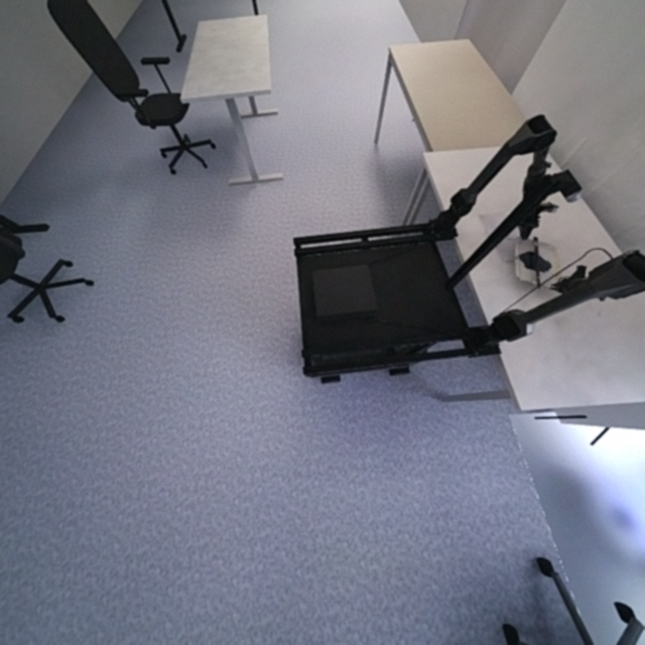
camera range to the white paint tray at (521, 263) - 1.0 metres.
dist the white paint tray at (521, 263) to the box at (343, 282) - 0.8 metres.
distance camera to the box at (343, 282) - 0.9 metres.
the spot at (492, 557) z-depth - 1.2 metres.
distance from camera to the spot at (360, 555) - 1.2 metres.
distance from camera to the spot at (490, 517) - 1.2 metres.
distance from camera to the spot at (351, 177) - 2.3 metres.
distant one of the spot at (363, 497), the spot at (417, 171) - The spot at (417, 171).
